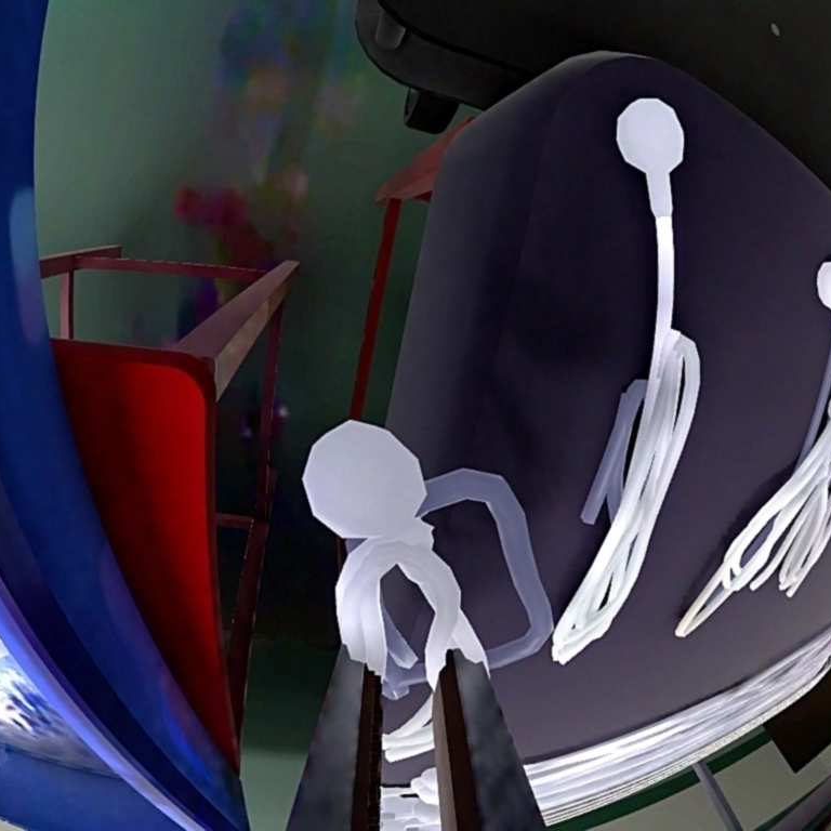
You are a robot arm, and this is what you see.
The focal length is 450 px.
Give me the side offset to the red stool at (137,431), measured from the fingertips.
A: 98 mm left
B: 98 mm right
A: 98 mm left
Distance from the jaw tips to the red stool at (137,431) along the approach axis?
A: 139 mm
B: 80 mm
B: 80 mm
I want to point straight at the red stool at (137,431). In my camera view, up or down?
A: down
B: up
B: up
